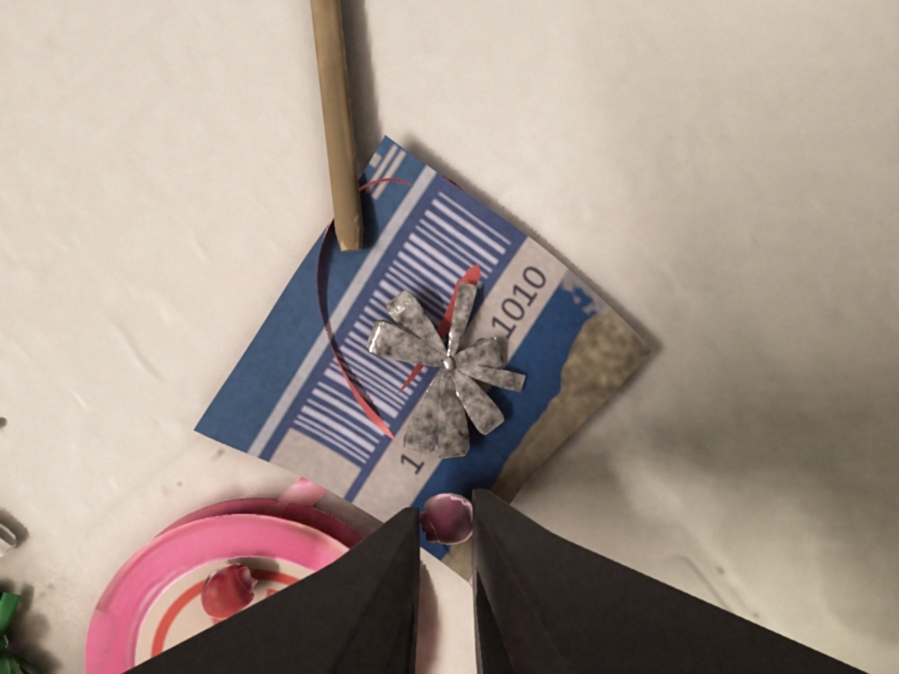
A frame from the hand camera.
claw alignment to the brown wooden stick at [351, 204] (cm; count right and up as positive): (-1.8, 6.0)
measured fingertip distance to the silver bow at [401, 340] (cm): 3.7
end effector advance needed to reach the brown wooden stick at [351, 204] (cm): 1.5
